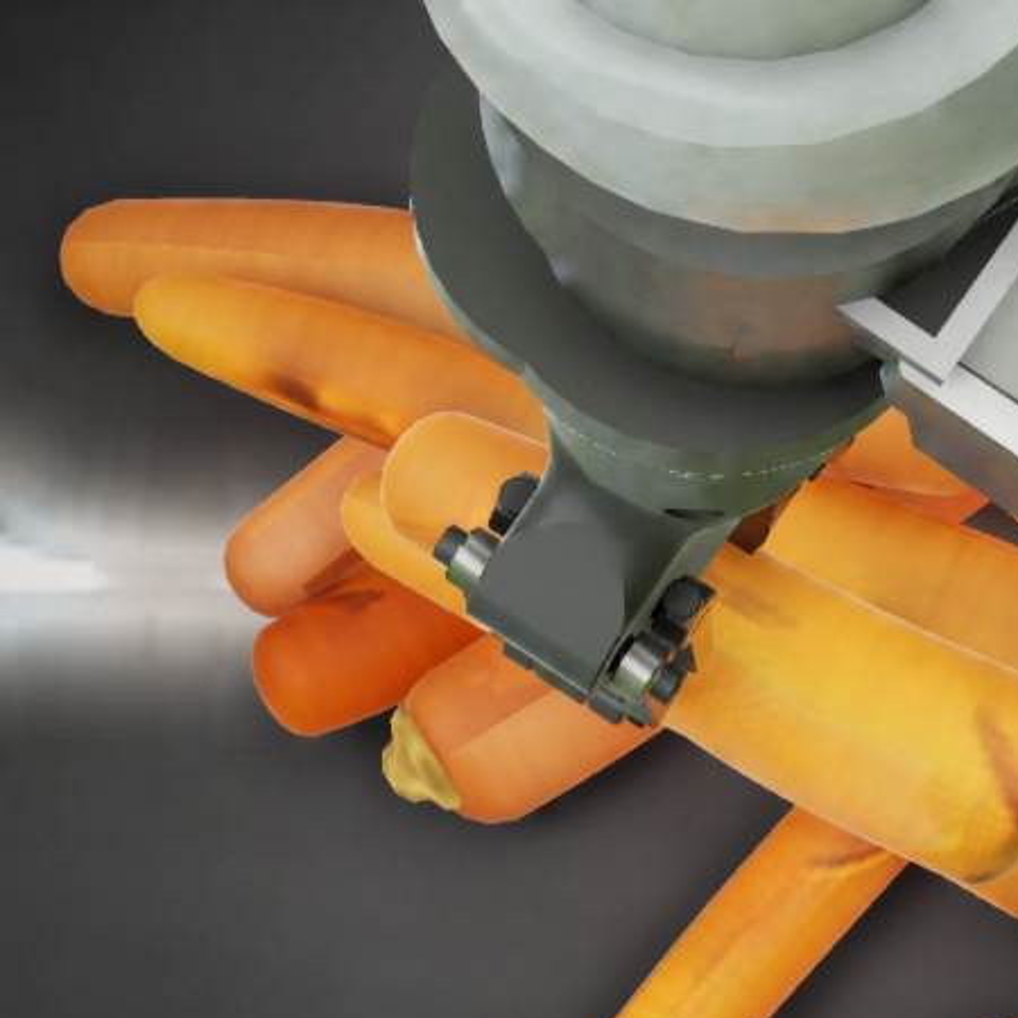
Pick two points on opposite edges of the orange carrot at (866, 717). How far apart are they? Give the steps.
Actual size ≈ 3.8 cm
Opposite edges: (821, 816), (910, 624)
Size in pixels = √((910 - 821)² + (816 - 624)²) = 212 px
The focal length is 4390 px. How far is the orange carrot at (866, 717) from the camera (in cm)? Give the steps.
Depth = focal length × actual size / size in pixels = 4390 × 3.8 / 212 = 78.7 cm
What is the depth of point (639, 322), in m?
0.591
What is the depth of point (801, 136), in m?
0.478
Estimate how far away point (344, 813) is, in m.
0.954
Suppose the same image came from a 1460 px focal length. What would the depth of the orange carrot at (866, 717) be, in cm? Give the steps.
Depth = focal length × actual size / size in pixels = 1460 × 3.8 / 212 = 26.2 cm
